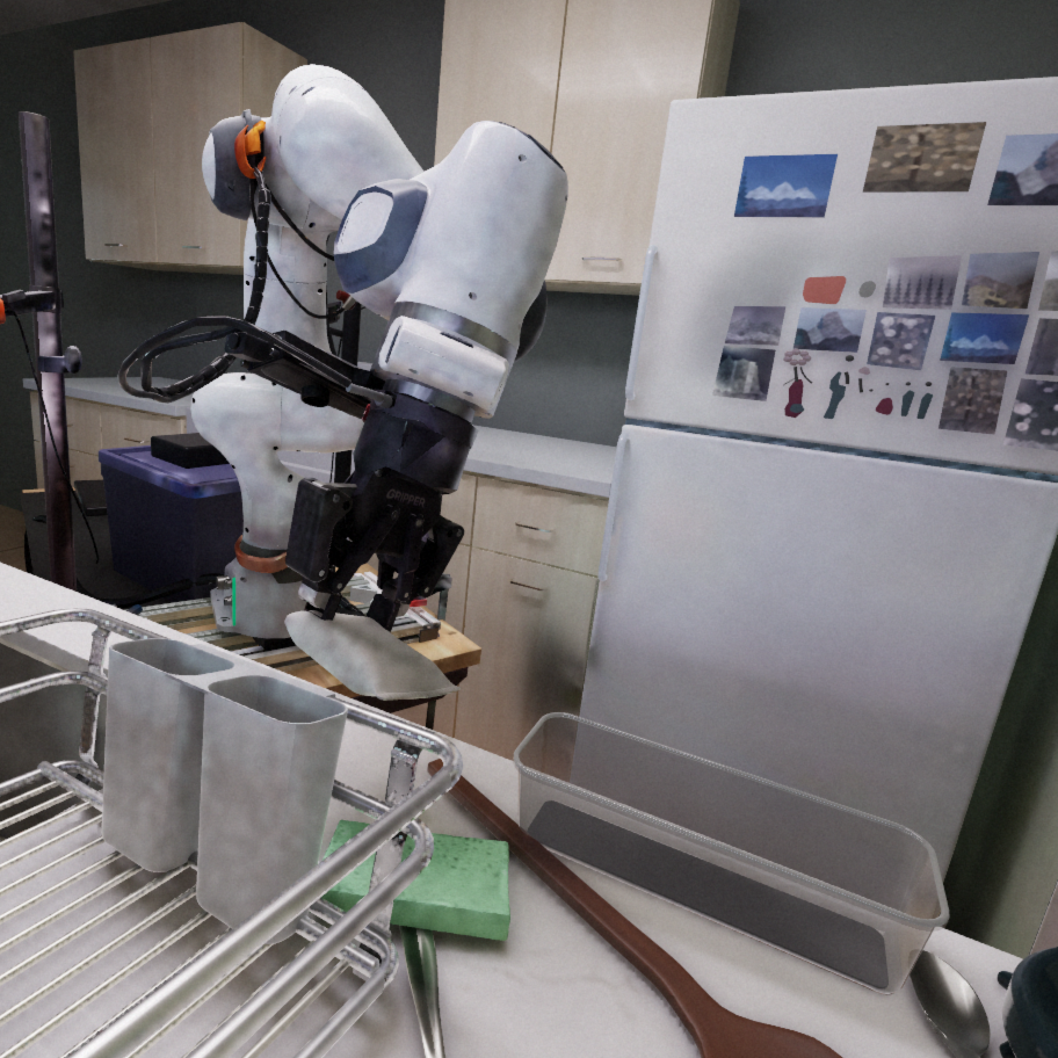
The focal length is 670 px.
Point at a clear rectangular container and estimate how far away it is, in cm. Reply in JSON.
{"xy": [671, 818], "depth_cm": 44.6}
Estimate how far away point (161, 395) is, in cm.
52.7
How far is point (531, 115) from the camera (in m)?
1.828
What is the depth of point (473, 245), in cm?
40.5
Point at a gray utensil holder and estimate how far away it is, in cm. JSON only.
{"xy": [237, 729], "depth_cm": 32.4}
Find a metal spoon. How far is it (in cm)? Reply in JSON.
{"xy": [415, 947], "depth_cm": 35.0}
